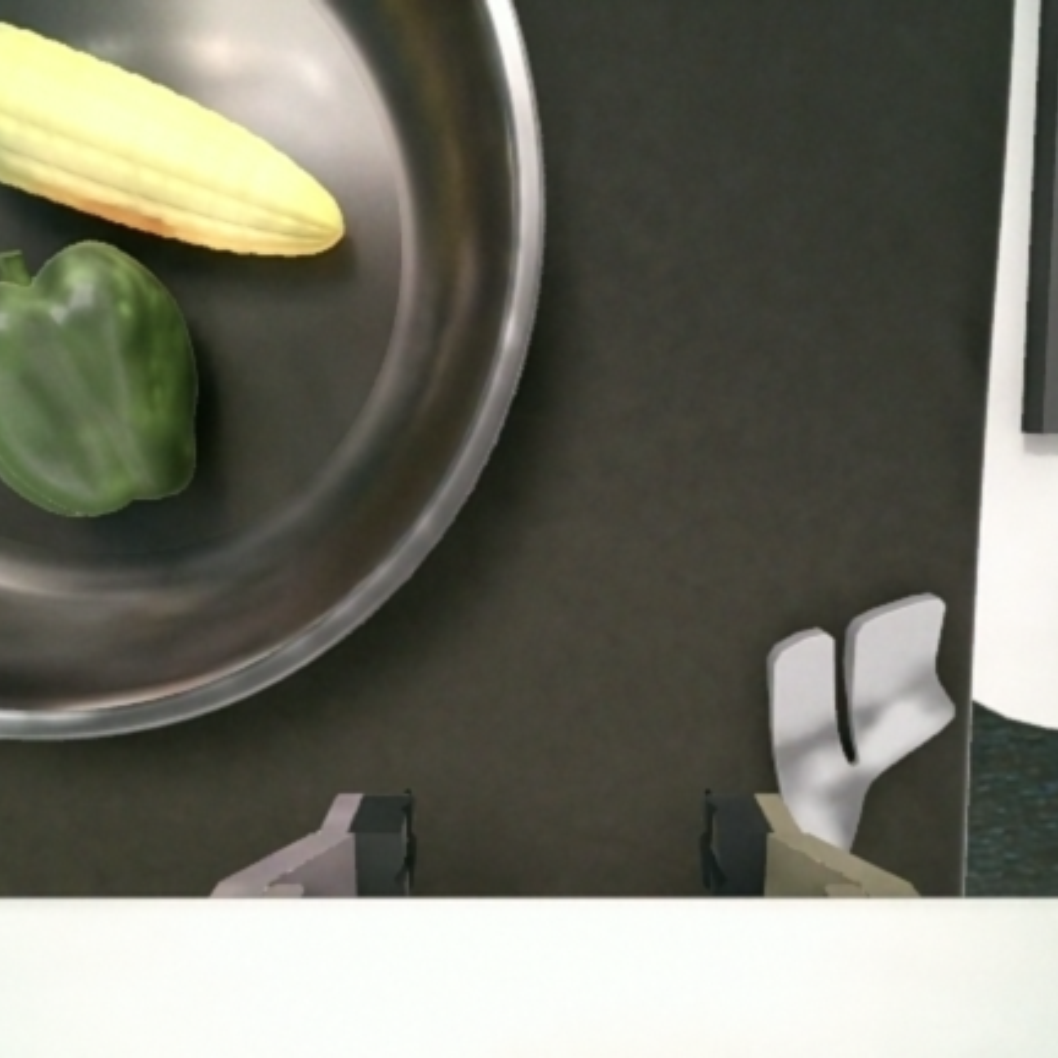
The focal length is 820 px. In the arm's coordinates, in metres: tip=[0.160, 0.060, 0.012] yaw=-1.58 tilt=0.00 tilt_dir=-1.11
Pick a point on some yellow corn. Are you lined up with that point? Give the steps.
Yellow corn: at (60, 143)
Spot straight below the gripper: (551, 696)
Gap right in the image: about -0.105 m
Gap up in the image: about 0.138 m
Image right, in the arm's axes = (cos(yaw), sin(yaw)) = (cos(-1.58), sin(-1.58)) = (-0.009, -1.000)
Image up, in the arm's axes = (-sin(yaw), cos(yaw)) = (1.000, -0.009)
Move = gap right * image right + gap up * image up = -0.105 * (-0.009, -1.000) + 0.138 * (1.000, -0.009) = (0.139, 0.104) m
New position = tip + move = (0.160, 0.060) + (0.139, 0.104) = (0.299, 0.164) m
Distance to move = sqrt(0.139^2 + 0.104^2) = 0.174 m
Lined up (within 0.02 m)? 0.174 >= 0.02, so no
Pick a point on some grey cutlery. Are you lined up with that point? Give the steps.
Grey cutlery: at (877, 691)
Spot straight below the gripper: (551, 696)
Gap right in the image: about 0.089 m
Gap up in the image: about 0.005 m
Image right, in the arm's axes = (cos(yaw), sin(yaw)) = (cos(-1.58), sin(-1.58)) = (-0.009, -1.000)
Image up, in the arm's axes = (-sin(yaw), cos(yaw)) = (1.000, -0.009)
Move = gap right * image right + gap up * image up = 0.089 * (-0.009, -1.000) + 0.005 * (1.000, -0.009) = (0.004, -0.089) m
New position = tip + move = (0.160, 0.060) + (0.004, -0.089) = (0.164, -0.029) m
Distance to move = sqrt(0.004^2 + (-0.089)^2) = 0.089 m
Lined up (within 0.02 m)? 0.089 >= 0.02, so no
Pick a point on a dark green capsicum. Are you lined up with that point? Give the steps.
Dark green capsicum: at (89, 336)
Spot straight below the gripper: (551, 696)
Gap right in the image: about -0.098 m
Gap up in the image: about 0.097 m
Image right, in the arm's axes = (cos(yaw), sin(yaw)) = (cos(-1.58), sin(-1.58)) = (-0.009, -1.000)
Image up, in the arm's axes = (-sin(yaw), cos(yaw)) = (1.000, -0.009)
Move = gap right * image right + gap up * image up = -0.098 * (-0.009, -1.000) + 0.097 * (1.000, -0.009) = (0.098, 0.097) m
New position = tip + move = (0.160, 0.060) + (0.098, 0.097) = (0.258, 0.157) m
Distance to move = sqrt(0.098^2 + 0.097^2) = 0.138 m
Lined up (within 0.02 m)? 0.138 >= 0.02, so no
